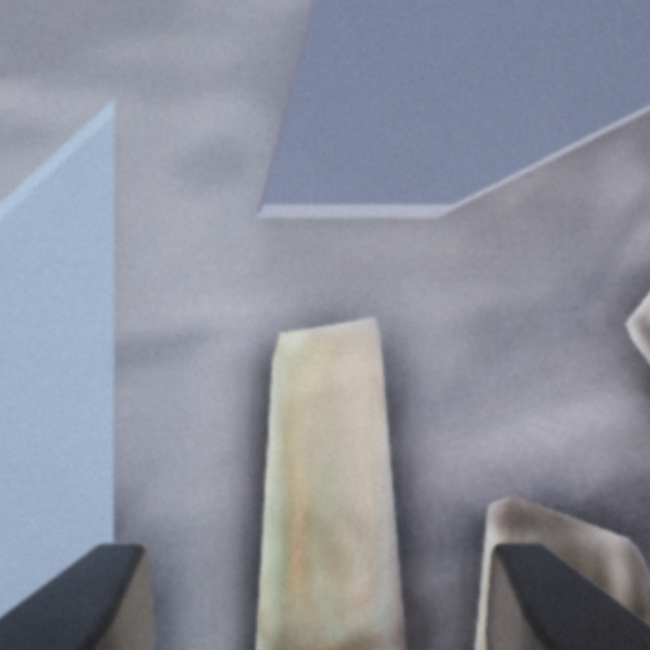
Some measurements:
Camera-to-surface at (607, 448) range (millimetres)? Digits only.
117
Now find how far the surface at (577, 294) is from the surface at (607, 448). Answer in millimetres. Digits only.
20
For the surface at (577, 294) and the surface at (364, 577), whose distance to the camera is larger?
surface at (577, 294)
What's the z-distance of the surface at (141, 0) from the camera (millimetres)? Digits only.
123
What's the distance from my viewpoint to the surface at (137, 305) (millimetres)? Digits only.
114
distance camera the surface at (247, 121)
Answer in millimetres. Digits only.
123
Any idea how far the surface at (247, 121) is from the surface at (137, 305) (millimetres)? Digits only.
26
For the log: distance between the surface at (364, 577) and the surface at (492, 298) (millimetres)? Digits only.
38
